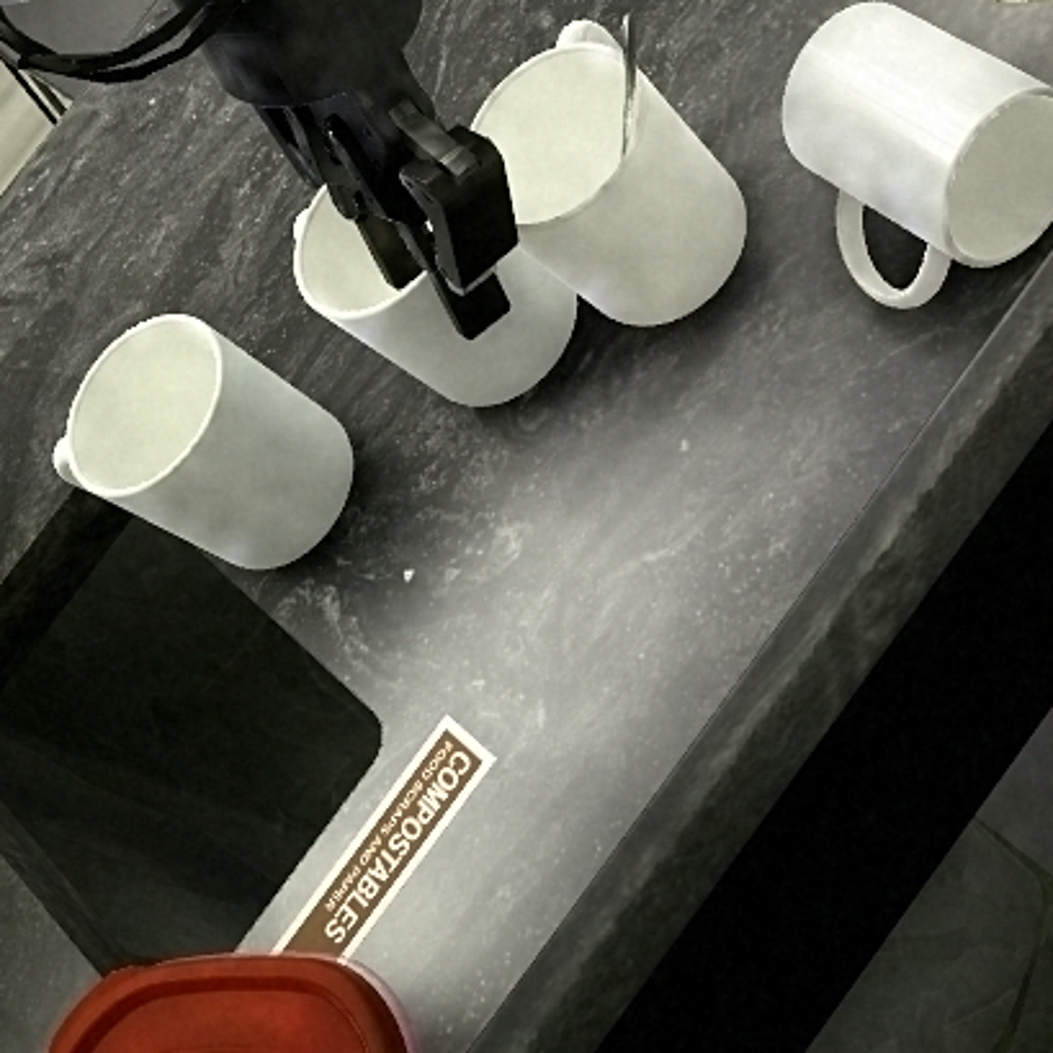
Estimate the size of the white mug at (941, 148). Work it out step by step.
Physical size ~ 10.5 cm
Opposite edges: (869, 3), (998, 262)
Apparent size = sqrt((998 - 869)**2 + (262 - 3)**2) = 289 px
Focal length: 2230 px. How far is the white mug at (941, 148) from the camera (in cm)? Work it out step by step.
Depth = focal length * physical size / apparent size = 2230 * 10.5 / 289 = 81.0 cm
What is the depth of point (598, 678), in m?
0.811
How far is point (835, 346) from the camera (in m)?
0.823
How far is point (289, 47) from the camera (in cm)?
70.0
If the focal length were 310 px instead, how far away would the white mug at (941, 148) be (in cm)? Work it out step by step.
Depth = focal length * physical size / apparent size = 310 * 10.5 / 289 = 11.3 cm
